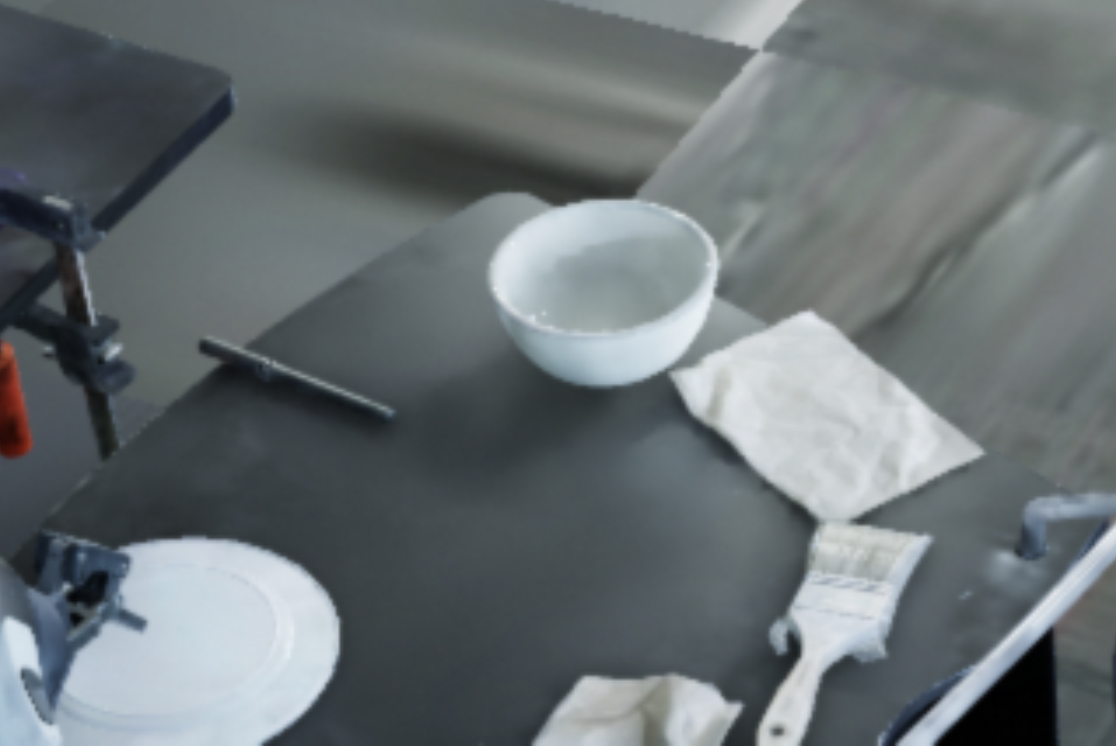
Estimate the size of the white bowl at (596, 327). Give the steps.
Physical size ≈ 12.7 cm
Edge pixels: (490, 292), (713, 292)
Size in pixels = 713 - 490 = 223 px
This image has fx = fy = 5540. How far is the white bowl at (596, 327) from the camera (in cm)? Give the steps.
Distance = focal length * physical size / size in pixels = 5540 * 12.7 / 223 = 315.5 cm
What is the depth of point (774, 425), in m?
3.130
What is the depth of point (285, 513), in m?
3.103
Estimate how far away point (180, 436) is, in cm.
316.5
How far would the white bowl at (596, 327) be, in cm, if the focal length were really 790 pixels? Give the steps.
Distance = focal length * physical size / size in pixels = 790 * 12.7 / 223 = 45.0 cm
